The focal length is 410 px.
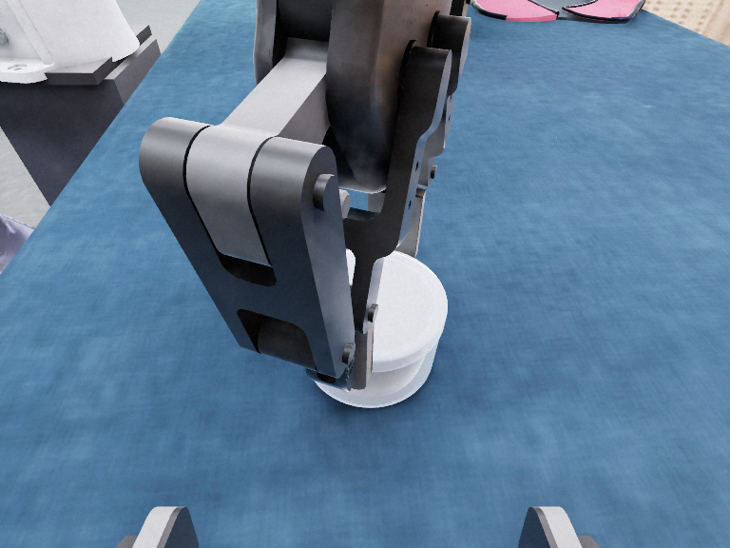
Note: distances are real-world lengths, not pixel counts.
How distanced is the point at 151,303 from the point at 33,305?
0.06 metres

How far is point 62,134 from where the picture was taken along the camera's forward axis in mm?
461

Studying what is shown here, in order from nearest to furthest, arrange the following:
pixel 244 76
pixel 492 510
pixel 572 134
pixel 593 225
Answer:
pixel 492 510 < pixel 593 225 < pixel 572 134 < pixel 244 76

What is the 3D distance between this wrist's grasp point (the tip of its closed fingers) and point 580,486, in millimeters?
92

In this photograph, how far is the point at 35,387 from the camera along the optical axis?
0.17 meters

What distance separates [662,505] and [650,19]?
2.438ft

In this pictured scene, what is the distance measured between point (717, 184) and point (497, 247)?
0.19m

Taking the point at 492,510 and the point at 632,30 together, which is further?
the point at 632,30

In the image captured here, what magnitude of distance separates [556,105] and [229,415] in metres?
0.39

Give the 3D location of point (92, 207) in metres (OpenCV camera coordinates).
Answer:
(-0.173, -0.042, 0.264)

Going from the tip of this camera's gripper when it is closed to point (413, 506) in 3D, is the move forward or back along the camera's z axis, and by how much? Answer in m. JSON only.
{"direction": "forward", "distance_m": 0.039}

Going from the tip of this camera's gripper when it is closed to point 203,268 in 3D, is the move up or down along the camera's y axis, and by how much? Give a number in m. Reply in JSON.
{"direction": "up", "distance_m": 0.061}

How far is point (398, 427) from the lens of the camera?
16.4cm

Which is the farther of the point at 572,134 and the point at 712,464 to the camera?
the point at 572,134

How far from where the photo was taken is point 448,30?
0.331 feet

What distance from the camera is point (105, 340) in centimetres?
19.2

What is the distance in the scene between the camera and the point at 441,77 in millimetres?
83

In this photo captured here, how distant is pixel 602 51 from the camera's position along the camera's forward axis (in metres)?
0.51

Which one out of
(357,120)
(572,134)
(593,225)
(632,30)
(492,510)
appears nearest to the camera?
(357,120)

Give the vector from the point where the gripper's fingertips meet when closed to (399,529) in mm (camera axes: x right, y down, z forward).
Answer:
(13, 25, 34)

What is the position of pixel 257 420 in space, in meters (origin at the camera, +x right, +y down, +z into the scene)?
(-0.043, 0.058, 0.165)

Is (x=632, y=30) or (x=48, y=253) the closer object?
(x=48, y=253)

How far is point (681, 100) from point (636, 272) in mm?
291

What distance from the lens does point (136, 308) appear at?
0.20 metres

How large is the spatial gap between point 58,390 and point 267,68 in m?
0.17

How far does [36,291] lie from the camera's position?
21.2 centimetres

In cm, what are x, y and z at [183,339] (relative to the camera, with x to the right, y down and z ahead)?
(-8.4, 3.0, 19.3)
